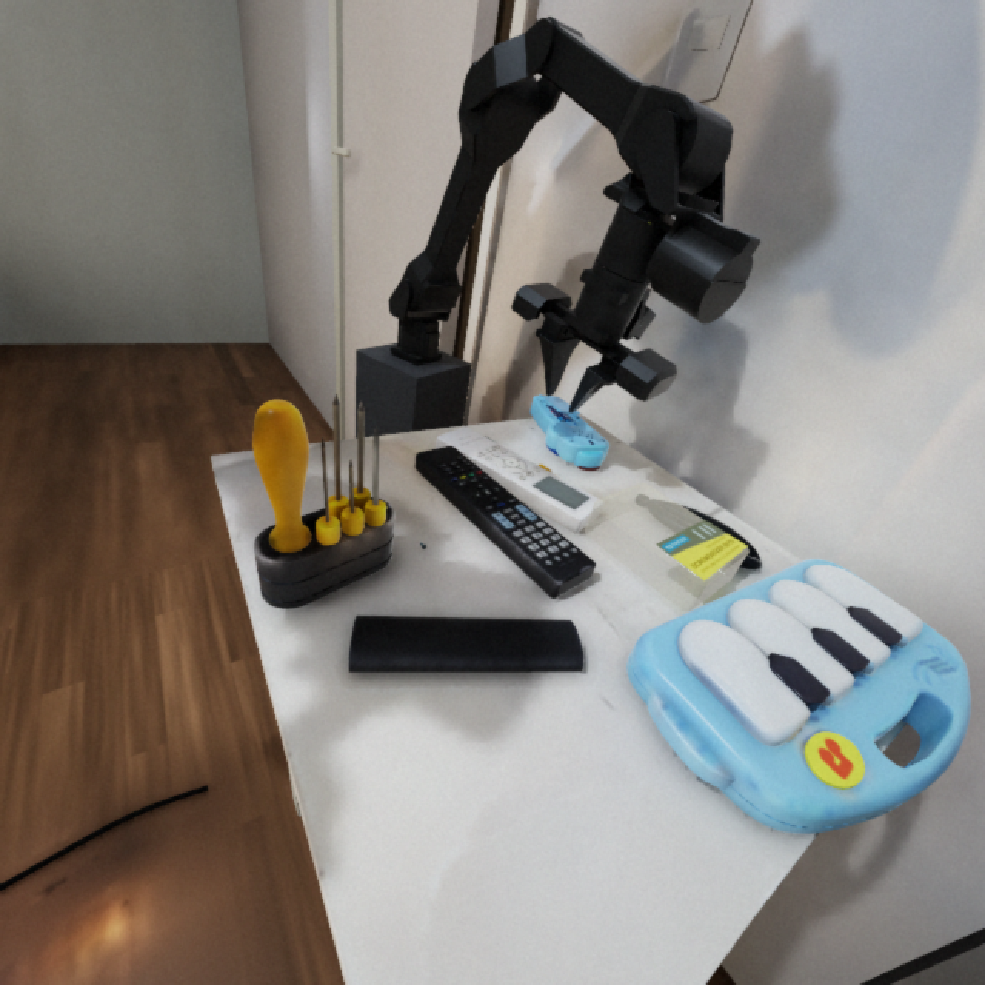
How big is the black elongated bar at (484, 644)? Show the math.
Real size: about 15.1 cm
Opposite edges: (350, 644), (581, 644)
Apparent size = 581 - 350 = 231 px
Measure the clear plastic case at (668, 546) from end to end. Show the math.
Real size: about 12.8 cm
Opposite edges: (598, 500), (724, 584)
Apparent size = sqrt((724 - 598)^2 + (584 - 500)^2) = 151 px
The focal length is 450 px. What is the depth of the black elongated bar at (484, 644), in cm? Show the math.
Depth = focal length * real size / apparent size = 450 * 15.1 / 231 = 29.4 cm
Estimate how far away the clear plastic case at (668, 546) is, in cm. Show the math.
Depth = focal length * real size / apparent size = 450 * 12.8 / 151 = 38.1 cm
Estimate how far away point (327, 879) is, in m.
0.196
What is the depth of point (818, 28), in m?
0.426
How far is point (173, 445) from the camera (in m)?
1.699
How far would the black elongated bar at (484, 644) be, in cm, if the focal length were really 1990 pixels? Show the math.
Depth = focal length * real size / apparent size = 1990 * 15.1 / 231 = 130.1 cm
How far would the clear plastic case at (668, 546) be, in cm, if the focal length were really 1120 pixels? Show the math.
Depth = focal length * real size / apparent size = 1120 * 12.8 / 151 = 94.9 cm
